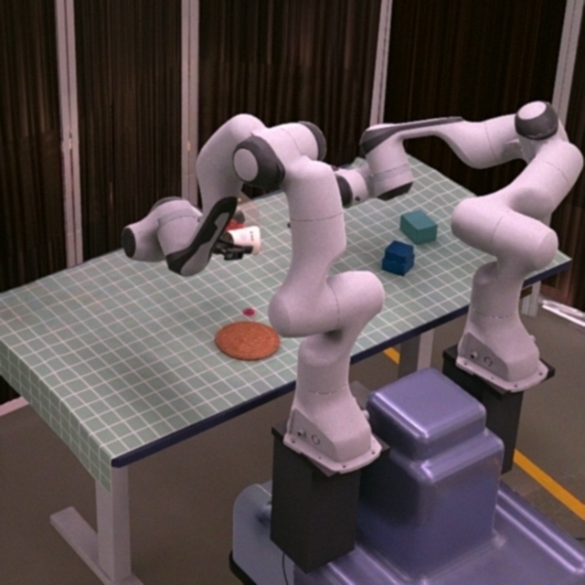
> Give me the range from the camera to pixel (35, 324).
It's about 3.79 m away.
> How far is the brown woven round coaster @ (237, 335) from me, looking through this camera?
The depth is 3.77 m.
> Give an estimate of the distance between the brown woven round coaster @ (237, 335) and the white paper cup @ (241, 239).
~0.23 m
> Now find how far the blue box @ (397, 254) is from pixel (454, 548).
Somewhere around 0.77 m.
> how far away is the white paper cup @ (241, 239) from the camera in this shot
The white paper cup @ (241, 239) sits about 3.75 m away.
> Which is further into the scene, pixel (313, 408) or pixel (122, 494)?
Pixel (122, 494) is deeper.
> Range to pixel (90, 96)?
I'd say 4.29 m.
